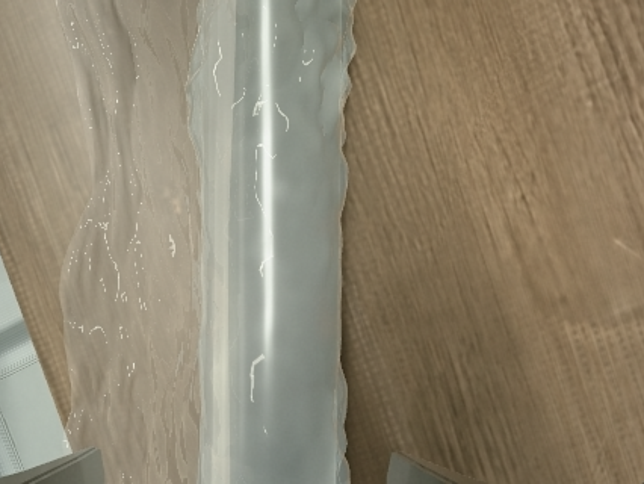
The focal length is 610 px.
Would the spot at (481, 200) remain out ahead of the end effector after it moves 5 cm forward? Yes.
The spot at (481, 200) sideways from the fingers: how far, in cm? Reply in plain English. Measured sideways from the fingers, the position of the spot at (481, 200) is 8.2 cm right.
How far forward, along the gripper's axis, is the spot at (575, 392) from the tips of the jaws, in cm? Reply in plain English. To be level with the spot at (575, 392), the gripper must still advance 5.4 cm.
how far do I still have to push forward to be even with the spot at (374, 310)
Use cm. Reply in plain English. Along where the gripper points, the separation between its tips and the spot at (374, 310) is 6.8 cm.
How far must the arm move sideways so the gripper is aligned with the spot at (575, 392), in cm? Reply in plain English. The lateral move that lines the hand up with the spot at (575, 392) is 11.6 cm right.
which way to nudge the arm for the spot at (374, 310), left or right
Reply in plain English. To line up with the spot at (374, 310), the gripper must shift right.
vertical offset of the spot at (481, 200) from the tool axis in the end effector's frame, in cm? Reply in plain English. For the arm to point straight at the spot at (481, 200), its up/down shift in gripper coordinates is 3.1 cm up.
